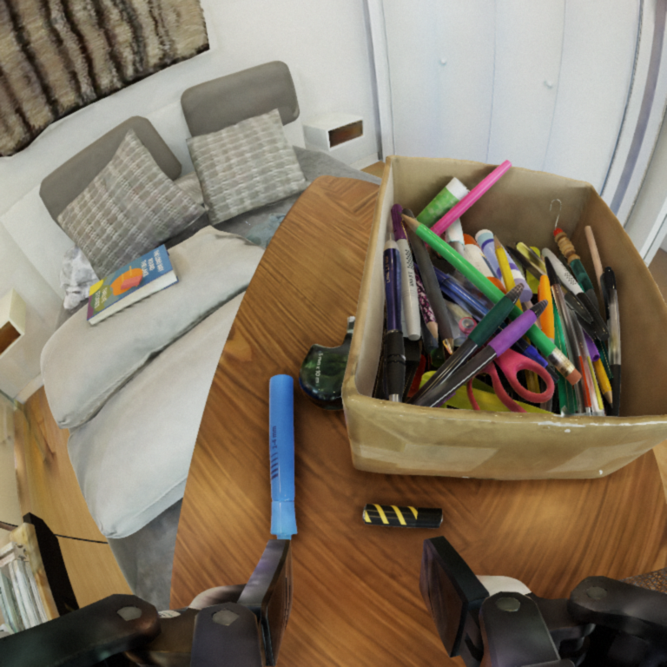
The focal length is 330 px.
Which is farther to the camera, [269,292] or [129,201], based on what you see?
[129,201]

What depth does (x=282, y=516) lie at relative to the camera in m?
0.182

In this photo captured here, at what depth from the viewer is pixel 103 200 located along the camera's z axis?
3.337 feet

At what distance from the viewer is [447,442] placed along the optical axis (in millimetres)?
135

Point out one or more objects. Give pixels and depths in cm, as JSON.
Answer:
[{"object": "plaid pillow", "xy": [127, 196], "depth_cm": 103.0}, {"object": "pink scissors", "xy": [518, 361], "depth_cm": 17.8}]

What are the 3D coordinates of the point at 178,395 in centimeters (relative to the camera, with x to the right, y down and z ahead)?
(-29.9, 12.0, 58.3)

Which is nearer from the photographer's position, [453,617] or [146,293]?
[453,617]

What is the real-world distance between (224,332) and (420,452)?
58.9cm

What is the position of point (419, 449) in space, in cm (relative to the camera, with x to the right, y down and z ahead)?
(4.0, 5.4, 14.6)

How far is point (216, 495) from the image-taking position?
0.208m

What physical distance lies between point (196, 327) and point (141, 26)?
158.7 centimetres

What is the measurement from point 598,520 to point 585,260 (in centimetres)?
22.6

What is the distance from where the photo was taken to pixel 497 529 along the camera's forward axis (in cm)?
17.3

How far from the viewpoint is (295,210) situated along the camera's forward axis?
16.04 inches

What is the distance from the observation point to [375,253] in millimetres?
183

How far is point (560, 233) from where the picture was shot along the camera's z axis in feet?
0.845

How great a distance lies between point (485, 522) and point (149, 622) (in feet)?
0.679

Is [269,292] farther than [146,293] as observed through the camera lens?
No
